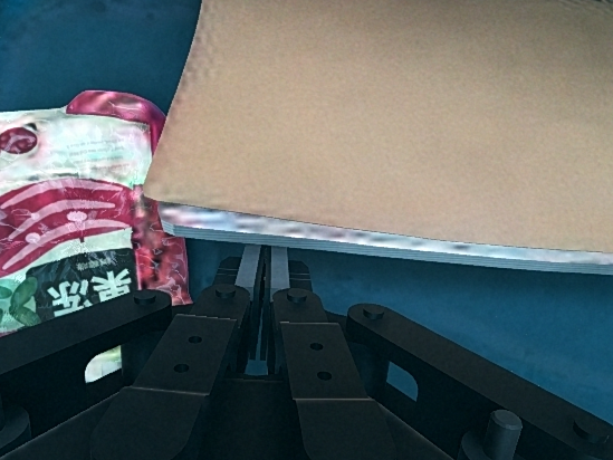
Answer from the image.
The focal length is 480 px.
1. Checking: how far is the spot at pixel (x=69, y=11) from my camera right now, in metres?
roughly 0.220 m
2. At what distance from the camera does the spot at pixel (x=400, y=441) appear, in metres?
roughly 0.074 m
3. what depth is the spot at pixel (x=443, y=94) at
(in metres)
roughly 0.192 m
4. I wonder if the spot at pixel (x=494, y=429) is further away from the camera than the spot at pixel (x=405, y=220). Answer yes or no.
no
